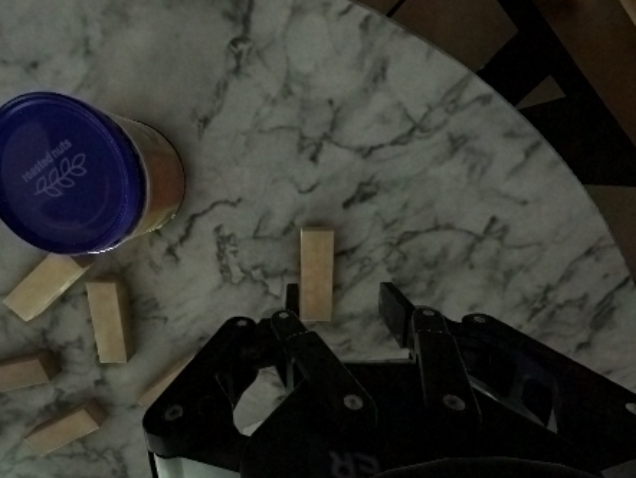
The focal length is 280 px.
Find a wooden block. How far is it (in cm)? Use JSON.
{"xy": [311, 303], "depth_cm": 22.3}
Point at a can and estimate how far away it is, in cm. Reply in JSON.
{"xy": [170, 173], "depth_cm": 18.8}
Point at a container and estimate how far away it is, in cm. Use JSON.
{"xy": [56, 146], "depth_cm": 14.8}
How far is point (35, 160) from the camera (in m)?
0.151
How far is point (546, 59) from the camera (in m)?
0.740
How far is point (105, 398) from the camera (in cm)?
27.0
